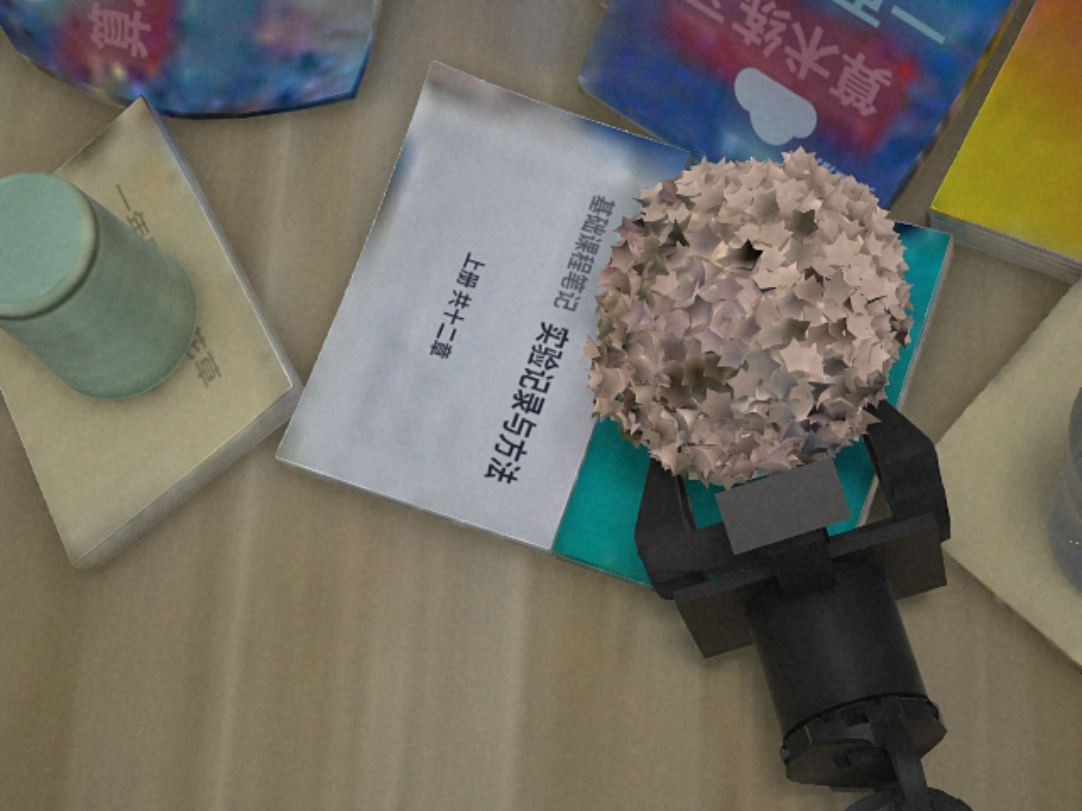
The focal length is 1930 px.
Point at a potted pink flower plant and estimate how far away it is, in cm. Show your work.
Location: (741, 325)
Edges: (692, 479), (809, 153)
Apparent size = √((809 - 692)² + (479 - 153)²) = 346 px
Physical size ≈ 13.1 cm
Distance from the camera = focal length × physical size / apparent size = 1930 × 13.1 / 346 = 73.1 cm
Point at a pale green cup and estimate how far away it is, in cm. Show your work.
Location: (92, 283)
Edges: (30, 351), (125, 224)
Apparent size = √((125 - 30)² + (351 - 224)²) = 159 px
Physical size ≈ 7.1 cm
Distance from the camera = focal length × physical size / apparent size = 1930 × 7.1 / 159 = 86.2 cm
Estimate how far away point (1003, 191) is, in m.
0.86
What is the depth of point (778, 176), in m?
0.71
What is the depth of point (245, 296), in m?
0.93
